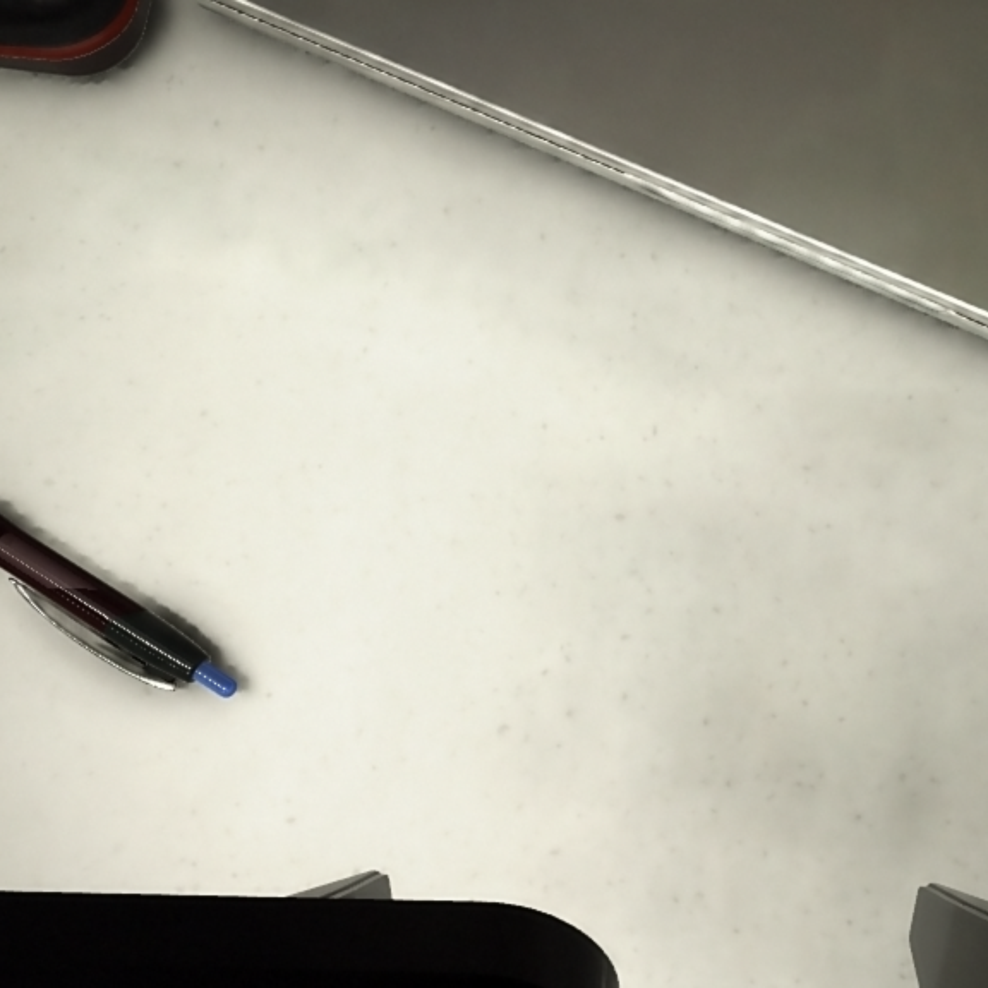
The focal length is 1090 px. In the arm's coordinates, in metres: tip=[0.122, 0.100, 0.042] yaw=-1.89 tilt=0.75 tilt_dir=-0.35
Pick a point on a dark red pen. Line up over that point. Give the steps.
Dark red pen: pixel (69, 585)
Where the gripper would land: (638, 843)
Gap right in the image ≈ -0.138 m
Gap up in the image ≈ 0.057 m
Image right, in the arm's axes = (cos(yaw), sin(yaw)) = (cos(-1.89), sin(-1.89)) = (-0.314, -0.949)
Image up, in the arm's axes = (-sin(yaw), cos(yaw)) = (0.949, -0.314)
Move = gap right · image right + gap up · image up = -0.138 · (-0.314, -0.949) + 0.057 · (0.949, -0.314) = (0.097, 0.113) m
Target = tip + move = (0.122, 0.100) + (0.097, 0.113) = (0.219, 0.213) m
Length of the move = √(0.097² + 0.113²) = 0.149 m
Already lined up (within 0.02 m)? 0.149 ≥ 0.02, so no
